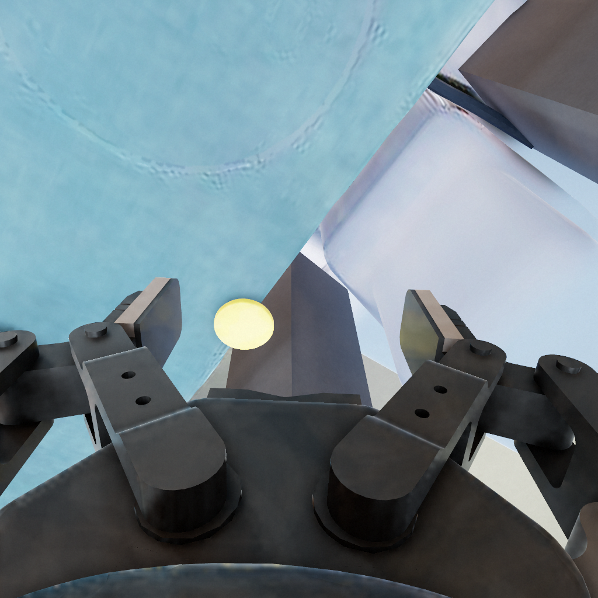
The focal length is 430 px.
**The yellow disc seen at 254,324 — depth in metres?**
0.355 m

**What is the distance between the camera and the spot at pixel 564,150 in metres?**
0.493 m

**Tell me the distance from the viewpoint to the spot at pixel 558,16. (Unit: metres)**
0.477 m

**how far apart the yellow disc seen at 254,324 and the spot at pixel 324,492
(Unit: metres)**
0.294 m

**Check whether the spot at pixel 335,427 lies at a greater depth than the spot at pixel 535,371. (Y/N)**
N

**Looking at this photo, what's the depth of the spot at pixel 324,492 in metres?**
0.064 m

